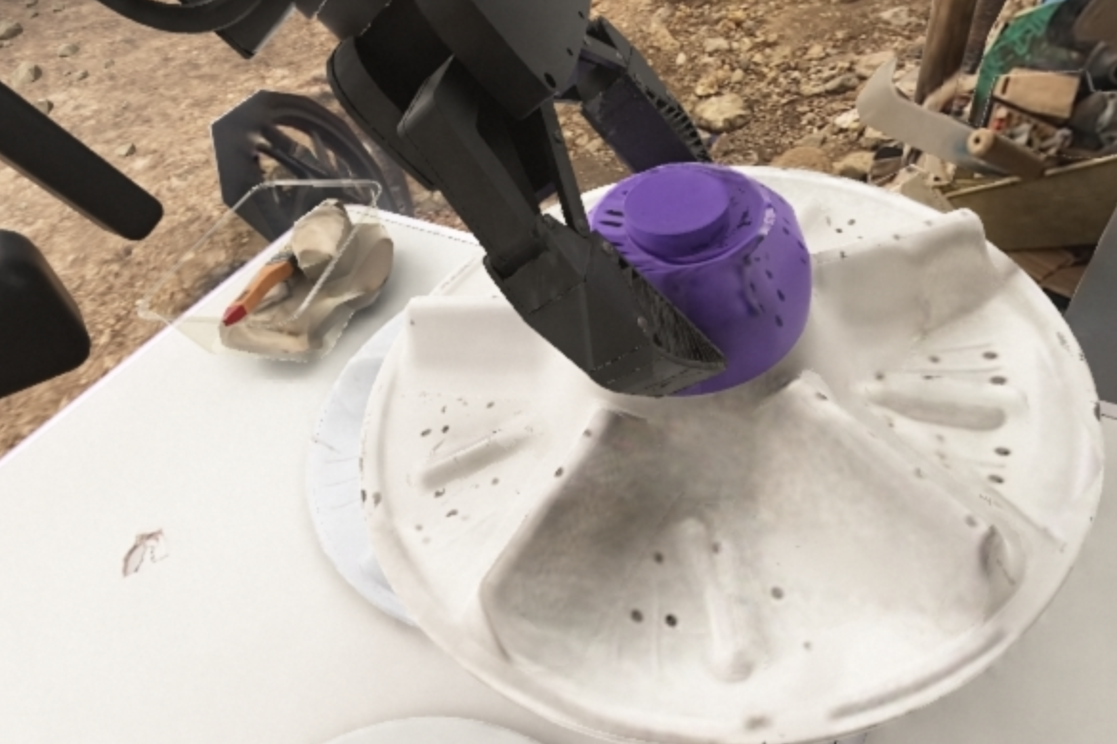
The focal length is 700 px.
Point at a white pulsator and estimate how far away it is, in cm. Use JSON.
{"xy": [906, 483], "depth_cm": 22.9}
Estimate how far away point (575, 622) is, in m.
0.251
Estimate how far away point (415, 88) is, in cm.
20.3
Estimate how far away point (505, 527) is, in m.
0.283
